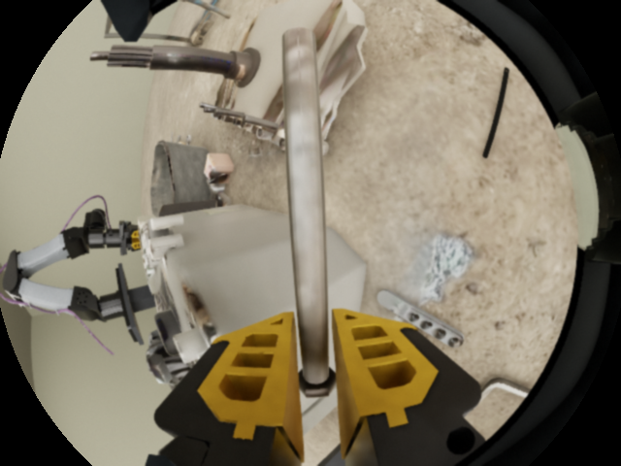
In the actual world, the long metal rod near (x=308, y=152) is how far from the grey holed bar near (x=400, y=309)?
0.273 m.
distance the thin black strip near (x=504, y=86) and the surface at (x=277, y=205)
0.408 m.
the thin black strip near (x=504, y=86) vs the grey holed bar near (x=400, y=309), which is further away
The grey holed bar.
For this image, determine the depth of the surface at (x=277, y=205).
0.415 m.
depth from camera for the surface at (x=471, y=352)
0.207 m.
